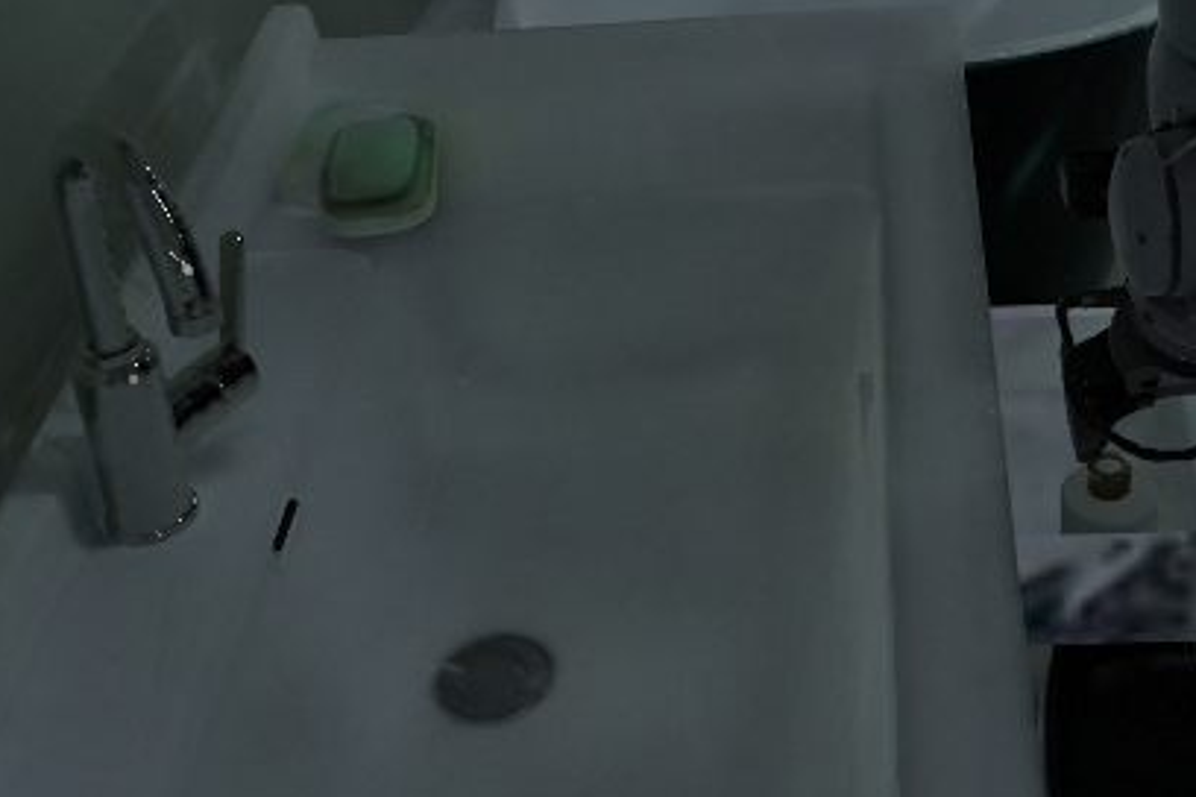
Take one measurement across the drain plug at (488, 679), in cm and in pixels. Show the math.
Physical span ≈ 6.9 cm
Edge pixels: (434, 679), (553, 679)
Span in pixels = 553 − 434 = 119 px
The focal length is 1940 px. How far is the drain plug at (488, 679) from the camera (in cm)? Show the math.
Depth = focal length × physical span / span in pixels = 1940 × 6.9 / 119 = 112.5 cm
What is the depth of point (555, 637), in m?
1.139
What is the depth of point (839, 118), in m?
1.379
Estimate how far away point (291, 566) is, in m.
1.048
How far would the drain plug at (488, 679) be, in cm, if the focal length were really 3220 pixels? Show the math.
Depth = focal length × physical span / span in pixels = 3220 × 6.9 / 119 = 186.7 cm
